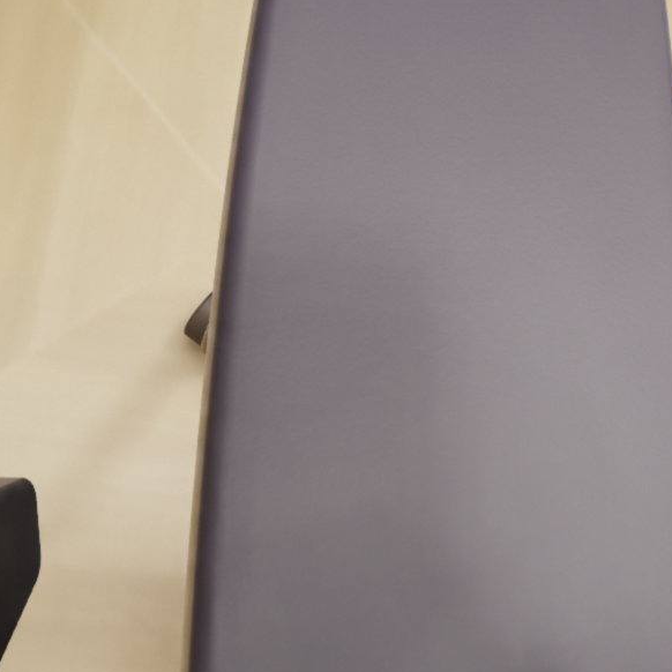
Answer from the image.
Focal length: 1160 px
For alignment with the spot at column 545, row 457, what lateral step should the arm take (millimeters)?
11 millimetres right.

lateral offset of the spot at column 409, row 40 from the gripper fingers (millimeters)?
9 millimetres left.

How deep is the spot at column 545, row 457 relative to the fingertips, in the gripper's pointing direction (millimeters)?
36 millimetres.

